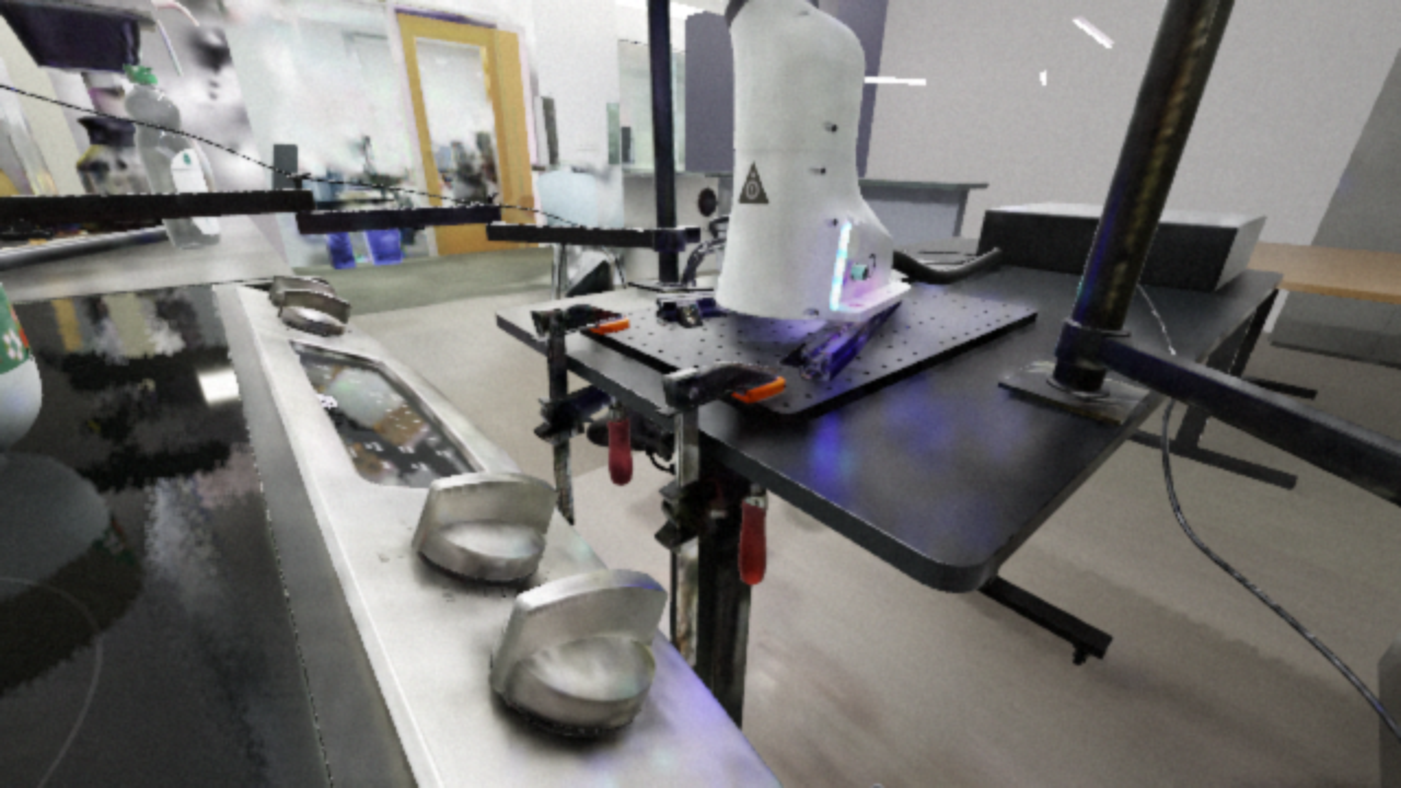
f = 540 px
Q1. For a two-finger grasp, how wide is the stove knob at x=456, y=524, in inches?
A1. Close to 2.0 inches.

